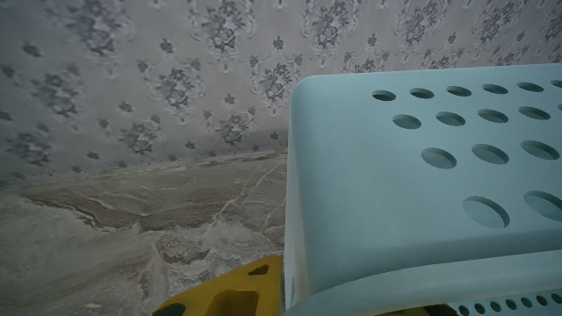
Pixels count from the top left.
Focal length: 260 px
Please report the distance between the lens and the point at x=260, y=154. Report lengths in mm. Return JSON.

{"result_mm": 375}

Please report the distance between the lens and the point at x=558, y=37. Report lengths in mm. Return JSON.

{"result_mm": 380}

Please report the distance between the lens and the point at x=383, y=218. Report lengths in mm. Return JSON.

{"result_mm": 51}

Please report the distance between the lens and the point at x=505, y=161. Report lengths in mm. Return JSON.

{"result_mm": 66}

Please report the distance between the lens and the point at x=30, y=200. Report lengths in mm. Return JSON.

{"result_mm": 288}

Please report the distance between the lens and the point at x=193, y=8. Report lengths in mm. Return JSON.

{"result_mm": 244}

